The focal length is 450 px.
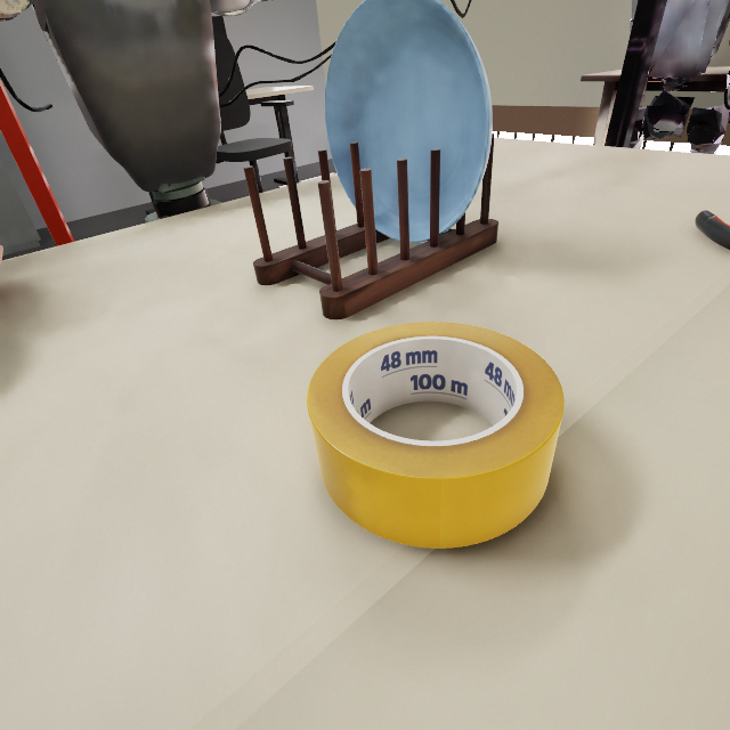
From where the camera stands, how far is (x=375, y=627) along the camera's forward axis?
160 mm

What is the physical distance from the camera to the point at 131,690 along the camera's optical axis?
149mm

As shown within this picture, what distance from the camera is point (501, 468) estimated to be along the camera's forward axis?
0.526 ft

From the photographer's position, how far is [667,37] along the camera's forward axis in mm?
1424

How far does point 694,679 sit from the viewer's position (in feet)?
0.458

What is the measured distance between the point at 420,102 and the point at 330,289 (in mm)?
184

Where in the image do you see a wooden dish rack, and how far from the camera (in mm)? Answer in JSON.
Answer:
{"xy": [395, 272], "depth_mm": 365}

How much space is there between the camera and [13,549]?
0.199 m

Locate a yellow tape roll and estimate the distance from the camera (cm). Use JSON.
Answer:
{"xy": [423, 361], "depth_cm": 24.2}

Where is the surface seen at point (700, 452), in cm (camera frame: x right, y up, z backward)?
(15.8, -4.1, -21.2)

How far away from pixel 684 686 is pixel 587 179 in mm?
623

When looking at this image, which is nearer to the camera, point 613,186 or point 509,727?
point 509,727

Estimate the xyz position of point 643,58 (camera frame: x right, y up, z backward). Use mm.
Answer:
(852, 936, -1382)

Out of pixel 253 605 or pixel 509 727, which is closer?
pixel 509 727

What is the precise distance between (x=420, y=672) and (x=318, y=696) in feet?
0.109

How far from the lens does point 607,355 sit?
0.280 meters

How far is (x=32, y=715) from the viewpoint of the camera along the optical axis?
0.146 metres

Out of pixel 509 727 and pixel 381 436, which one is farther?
pixel 381 436

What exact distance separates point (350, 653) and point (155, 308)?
328 millimetres
